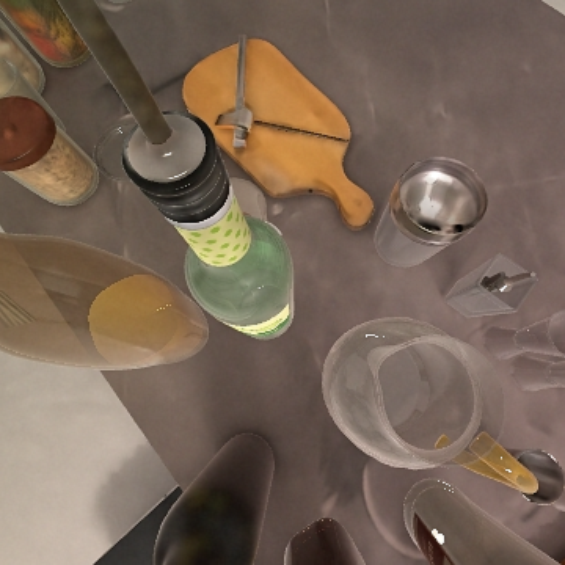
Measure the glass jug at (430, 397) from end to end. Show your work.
Actual span ≈ 14.4 cm
Opposite edges: (321, 376), (506, 412)
Span in the image = √((506 − 321)² + (412 − 376)²) = 188 px
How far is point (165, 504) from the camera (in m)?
0.909
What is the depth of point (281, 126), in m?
0.444
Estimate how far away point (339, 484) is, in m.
0.343
